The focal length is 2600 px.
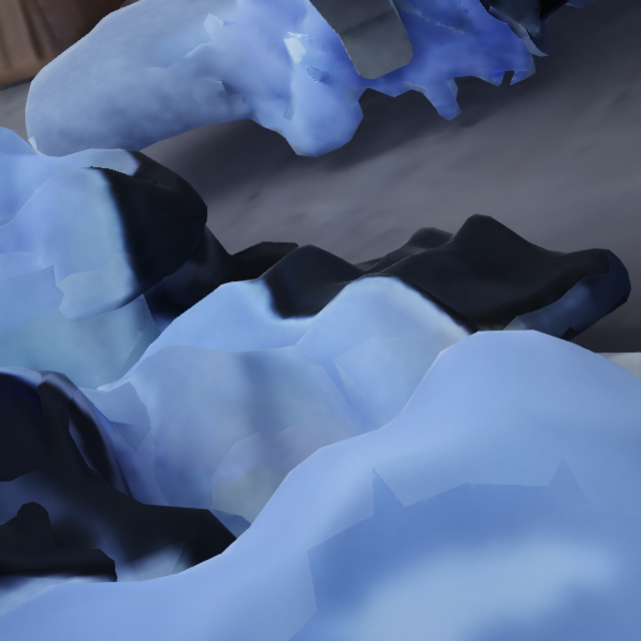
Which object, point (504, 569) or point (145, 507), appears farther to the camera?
point (145, 507)

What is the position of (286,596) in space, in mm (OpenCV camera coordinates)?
(-4, 32, 306)

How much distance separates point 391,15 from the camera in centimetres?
75.4

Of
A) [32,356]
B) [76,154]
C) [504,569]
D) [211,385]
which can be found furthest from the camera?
[76,154]

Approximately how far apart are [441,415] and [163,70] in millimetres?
480

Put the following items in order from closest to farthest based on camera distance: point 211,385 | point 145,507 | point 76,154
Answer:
point 145,507, point 211,385, point 76,154

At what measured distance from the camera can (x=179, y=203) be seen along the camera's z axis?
0.664 metres

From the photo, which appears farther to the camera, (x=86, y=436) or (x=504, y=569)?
(x=86, y=436)

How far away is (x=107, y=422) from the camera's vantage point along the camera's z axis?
0.510 m

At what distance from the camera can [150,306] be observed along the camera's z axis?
0.642 m

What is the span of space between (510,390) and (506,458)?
0.012 meters

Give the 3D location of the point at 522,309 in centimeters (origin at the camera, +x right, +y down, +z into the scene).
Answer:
(4.4, -0.2, 56.3)

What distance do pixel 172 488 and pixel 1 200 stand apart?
19.4cm

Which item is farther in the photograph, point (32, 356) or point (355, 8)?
point (355, 8)

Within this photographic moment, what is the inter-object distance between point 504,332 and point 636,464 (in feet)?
0.097

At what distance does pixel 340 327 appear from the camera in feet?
1.788

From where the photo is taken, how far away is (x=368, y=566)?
30.4cm

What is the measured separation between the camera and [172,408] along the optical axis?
514 millimetres

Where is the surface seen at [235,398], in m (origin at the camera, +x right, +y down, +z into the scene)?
(-0.017, 0.015, 0.516)

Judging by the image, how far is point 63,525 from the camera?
46.0 cm

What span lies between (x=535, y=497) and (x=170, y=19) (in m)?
0.521

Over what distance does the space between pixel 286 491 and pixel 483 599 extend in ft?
0.110

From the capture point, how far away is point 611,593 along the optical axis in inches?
11.63
